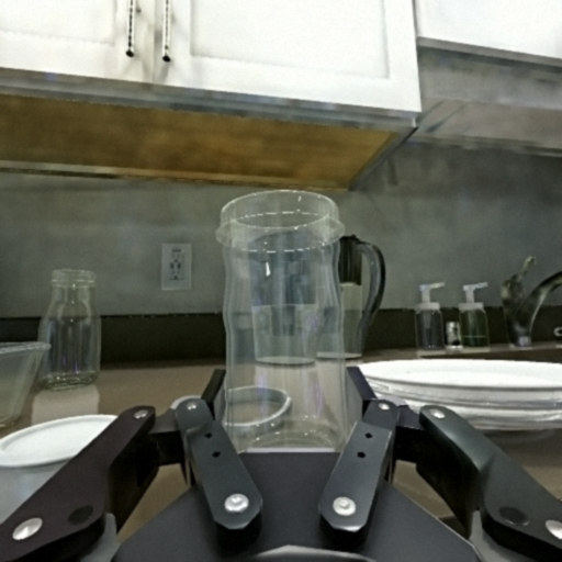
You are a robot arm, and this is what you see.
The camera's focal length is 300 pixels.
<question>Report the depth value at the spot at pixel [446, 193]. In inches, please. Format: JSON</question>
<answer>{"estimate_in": 35.7}</answer>
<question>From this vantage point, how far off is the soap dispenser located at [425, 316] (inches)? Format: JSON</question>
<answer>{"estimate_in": 29.6}</answer>
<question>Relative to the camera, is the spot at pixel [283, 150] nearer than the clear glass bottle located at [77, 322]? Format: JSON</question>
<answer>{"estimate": false}</answer>
